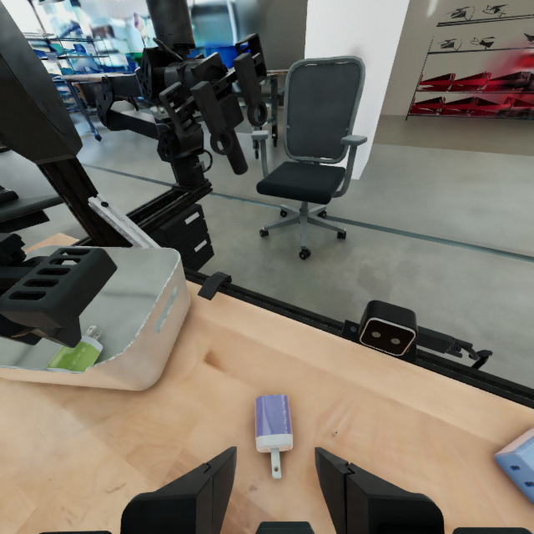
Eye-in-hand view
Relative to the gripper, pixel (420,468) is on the right.
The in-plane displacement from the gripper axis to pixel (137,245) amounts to 20.7 cm left and 18.2 cm up.
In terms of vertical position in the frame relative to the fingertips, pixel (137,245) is further up.
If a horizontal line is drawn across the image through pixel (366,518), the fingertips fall above it.
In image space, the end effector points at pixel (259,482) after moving down.
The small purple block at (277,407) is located 3.1 cm from the end effector's fingertips.
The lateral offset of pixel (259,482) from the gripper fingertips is 1.2 cm left.
